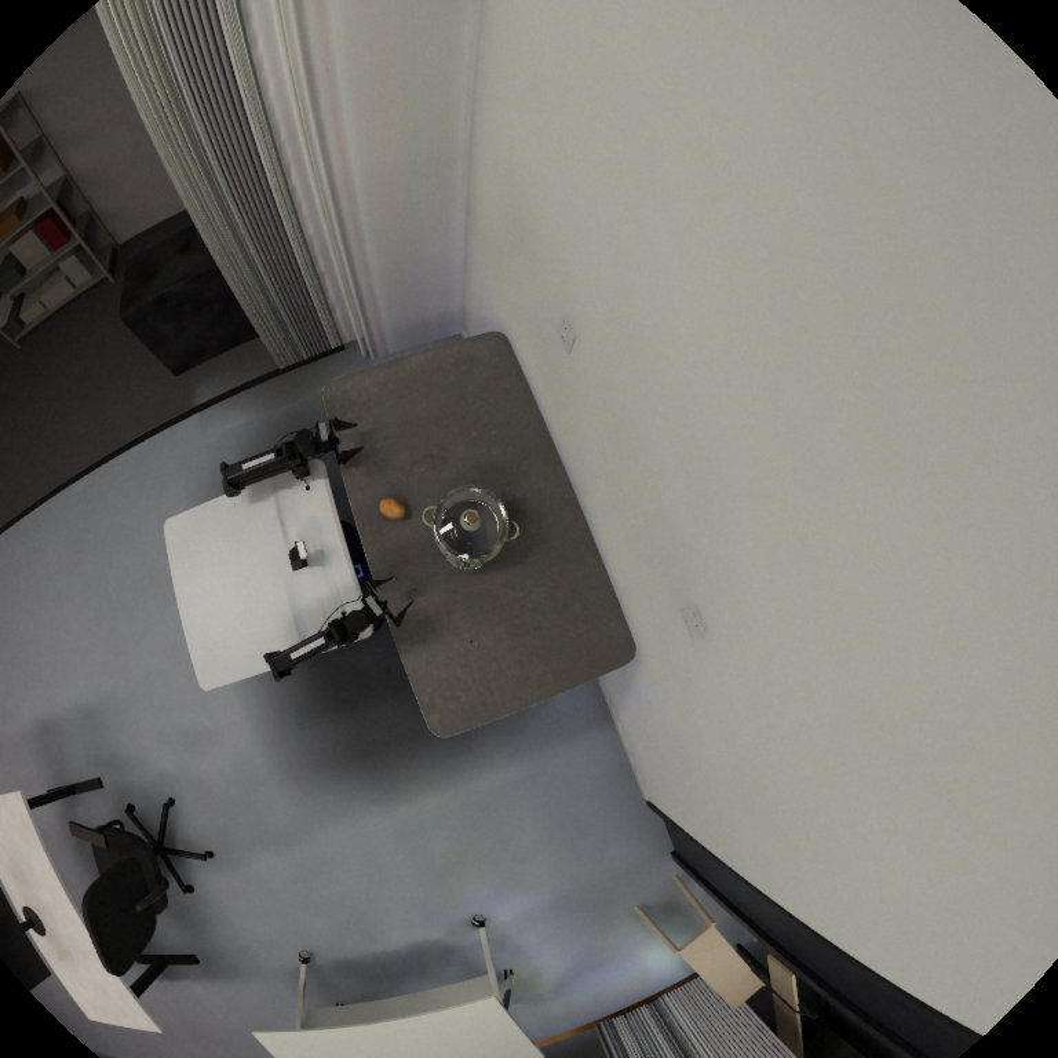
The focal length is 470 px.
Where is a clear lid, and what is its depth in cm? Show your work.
Pixel: (470, 507)
Edge pixels: (432, 522), (508, 522)
Size in pixels = 508 - 432 = 76 px
Physical size ≈ 23.7 cm
Depth = focal length * physical size / size in pixels = 470 * 23.7 / 76 = 146.6 cm
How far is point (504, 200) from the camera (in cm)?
127.1
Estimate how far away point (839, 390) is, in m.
0.499
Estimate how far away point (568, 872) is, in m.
2.035
